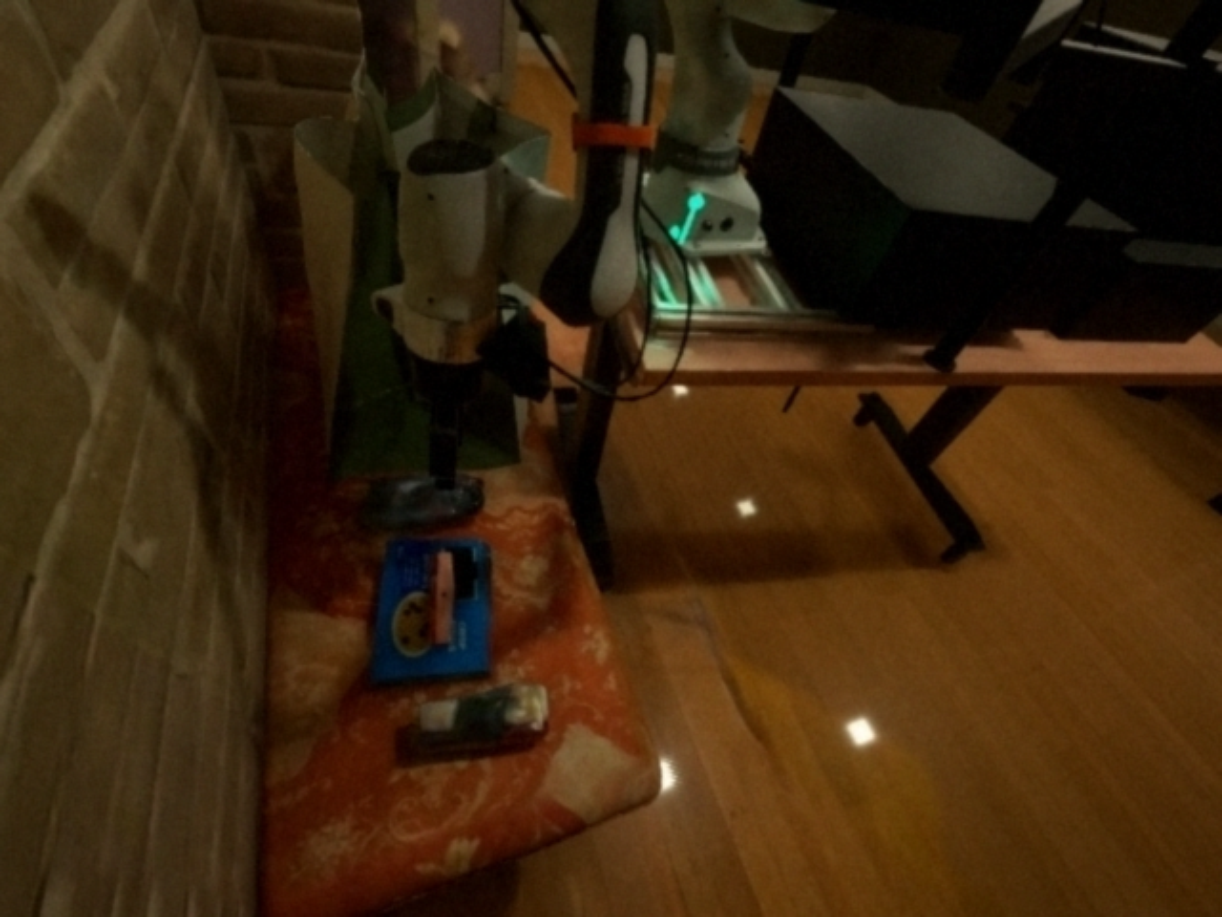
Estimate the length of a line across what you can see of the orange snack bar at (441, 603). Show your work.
True span ≈ 13.0 cm
Edge pixels: (441, 552), (441, 645)
Span in the image = 645 - 552 = 93 px
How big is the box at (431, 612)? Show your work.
True span ≈ 19.7 cm
Edge pixels: (431, 539), (431, 683)
Span in the image = 683 - 539 = 144 px
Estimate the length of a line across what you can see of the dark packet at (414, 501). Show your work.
True span ≈ 17.1 cm
Edge pixels: (364, 506), (484, 495)
Span in the image = √((484 - 364)² + (506 - 495)²) = 121 px
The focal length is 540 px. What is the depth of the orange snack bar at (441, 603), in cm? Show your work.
Distance from the camera = focal length · true span / span in the image = 540 · 13.0 / 93 = 75.5 cm
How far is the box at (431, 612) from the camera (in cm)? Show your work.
Distance from the camera = focal length · true span / span in the image = 540 · 19.7 / 144 = 73.9 cm
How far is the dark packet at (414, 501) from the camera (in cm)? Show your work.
Distance from the camera = focal length · true span / span in the image = 540 · 17.1 / 121 = 76.3 cm
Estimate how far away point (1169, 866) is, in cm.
113.9
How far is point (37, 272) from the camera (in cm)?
33.0
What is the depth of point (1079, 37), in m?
0.923
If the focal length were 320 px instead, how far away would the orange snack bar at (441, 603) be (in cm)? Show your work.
Distance from the camera = focal length · true span / span in the image = 320 · 13.0 / 93 = 44.7 cm
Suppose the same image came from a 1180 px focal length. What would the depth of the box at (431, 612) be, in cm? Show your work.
Distance from the camera = focal length · true span / span in the image = 1180 · 19.7 / 144 = 161.4 cm
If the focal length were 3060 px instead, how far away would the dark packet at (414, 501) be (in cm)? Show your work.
Distance from the camera = focal length · true span / span in the image = 3060 · 17.1 / 121 = 432.4 cm
